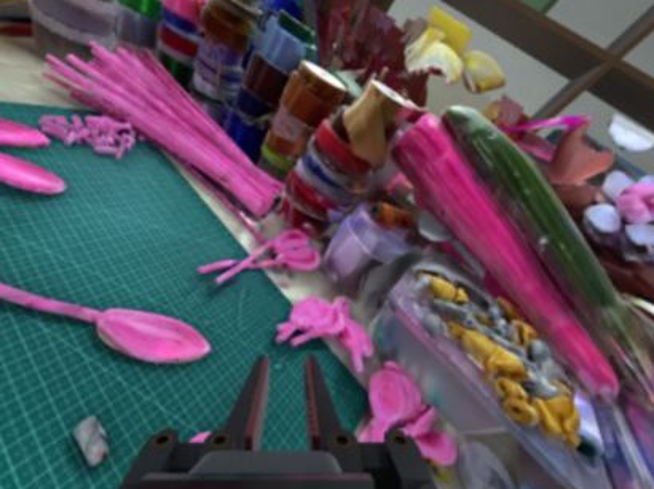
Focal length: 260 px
If the hand keeps moving straight where it points, how far until the fingertips are level with the clear box at pixel (413,349)? A rough figure will do. approx. 0.10 m
If the hand keeps moving straight where it points, how far until the fingertips are level with the packed green pipe cleaners at pixel (493,163)? A rough figure will do. approx. 0.10 m
If the hand keeps moving straight where it points, how far until the fingertips are level with the gold twisted decoration at pixel (480,352)? A rough figure will do. approx. 0.05 m
If the hand keeps moving straight where it points, how far until the fingertips are level with the point at (621,437)? A rough figure will do. approx. 0.05 m
If the hand keeps moving straight where it points, how far until the fingertips are level with the point at (423,158)? A rough figure will do. approx. 0.12 m
What's the left/right, up/down, in/out move that gets the jaws onto the long pink petal at pixel (149,344)? A rough figure will do. 0.09 m to the left; 0.01 m up; 0.01 m forward
